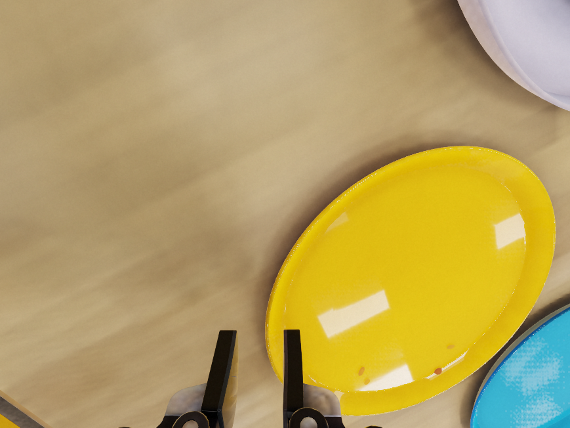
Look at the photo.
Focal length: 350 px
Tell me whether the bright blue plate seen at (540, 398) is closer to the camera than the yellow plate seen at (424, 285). No
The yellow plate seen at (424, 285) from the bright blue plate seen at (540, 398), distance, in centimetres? 20
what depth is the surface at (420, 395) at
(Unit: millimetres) 235
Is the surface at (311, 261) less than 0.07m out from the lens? No
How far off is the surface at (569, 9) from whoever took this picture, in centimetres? 15
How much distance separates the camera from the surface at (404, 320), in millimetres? 207
